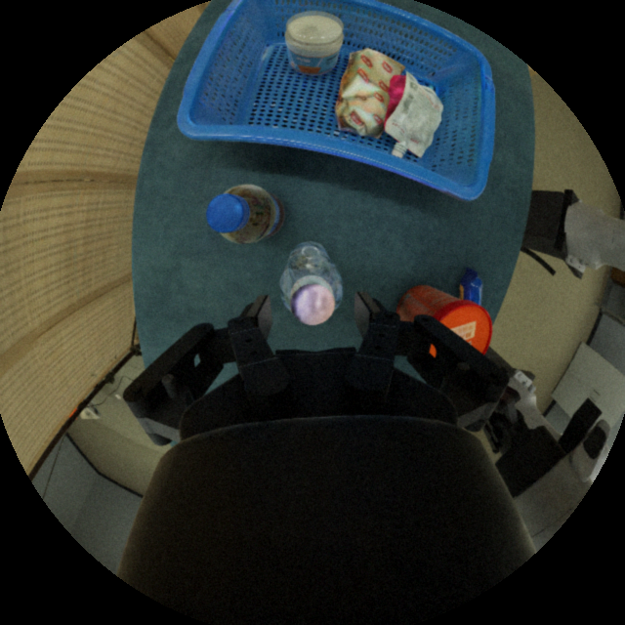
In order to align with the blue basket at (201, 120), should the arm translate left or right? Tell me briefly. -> Looks like left.
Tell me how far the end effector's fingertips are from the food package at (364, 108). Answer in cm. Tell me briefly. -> roughly 26.9 cm
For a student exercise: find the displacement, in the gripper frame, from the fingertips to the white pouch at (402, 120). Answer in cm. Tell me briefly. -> 11.8 cm right, 20.2 cm up and 13.9 cm forward, gripper frame.
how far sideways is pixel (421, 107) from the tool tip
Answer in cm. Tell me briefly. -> 14.8 cm right, more or less.
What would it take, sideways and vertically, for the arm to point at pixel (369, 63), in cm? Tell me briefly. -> Go 8.0 cm right and 29.9 cm up.
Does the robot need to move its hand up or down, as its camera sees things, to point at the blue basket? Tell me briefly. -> The gripper should go up.
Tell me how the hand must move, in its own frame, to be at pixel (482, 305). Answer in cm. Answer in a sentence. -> It's 33.6 cm right, 7.1 cm down and 18.5 cm forward in the gripper's frame.
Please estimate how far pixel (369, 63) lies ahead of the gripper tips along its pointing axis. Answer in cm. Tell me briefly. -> Around 14.4 cm to go.
